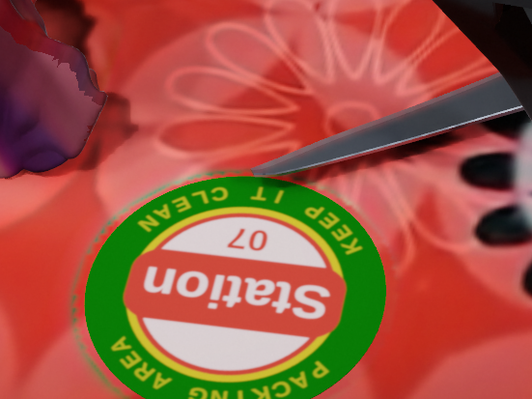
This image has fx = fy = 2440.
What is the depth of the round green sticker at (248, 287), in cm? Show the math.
Physical span ≈ 7.4 cm
Edges: (85, 287), (386, 287)
Span in pixels = 386 - 85 = 301 px
Distance from the camera = focal length · physical span / span in pixels = 2440 · 7.4 / 301 = 60.0 cm
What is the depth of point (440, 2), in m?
0.540
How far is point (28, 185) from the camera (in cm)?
62.9
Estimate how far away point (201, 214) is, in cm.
61.8
